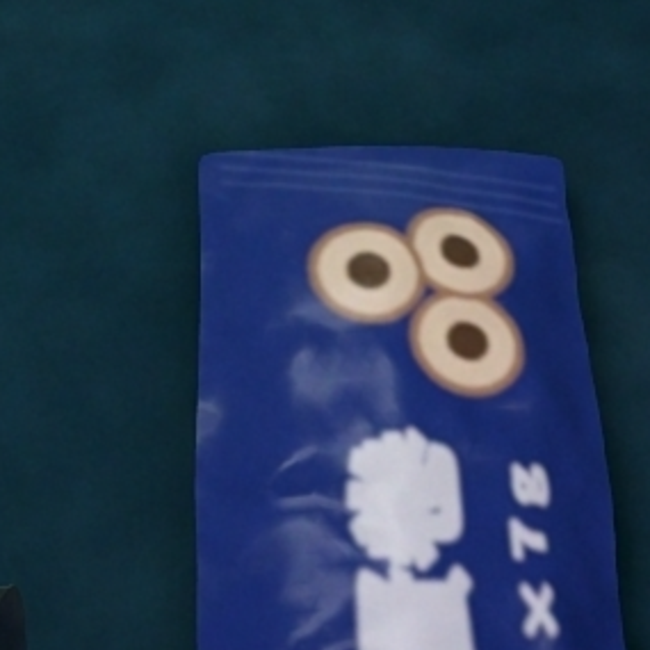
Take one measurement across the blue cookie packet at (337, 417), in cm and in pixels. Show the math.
Real size ≈ 6.3 cm
Edge pixels: (196, 417), (599, 417)
Size in the image = 599 − 196 = 403 px
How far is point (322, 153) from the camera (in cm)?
24.4
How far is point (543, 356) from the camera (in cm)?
21.7
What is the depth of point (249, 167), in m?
0.243
